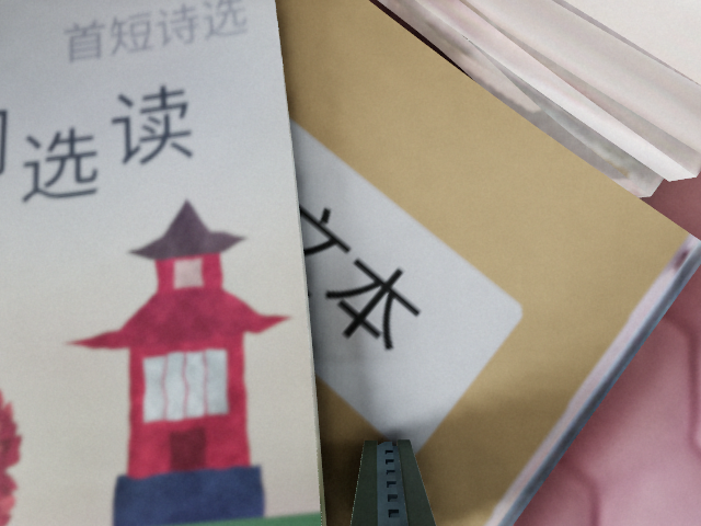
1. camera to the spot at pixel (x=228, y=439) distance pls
7.8 centimetres.
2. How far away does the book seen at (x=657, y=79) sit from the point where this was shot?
7.7 centimetres.
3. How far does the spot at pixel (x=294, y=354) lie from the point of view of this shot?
7.9 centimetres.
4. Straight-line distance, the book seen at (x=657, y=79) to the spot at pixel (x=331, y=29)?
9.6 centimetres.
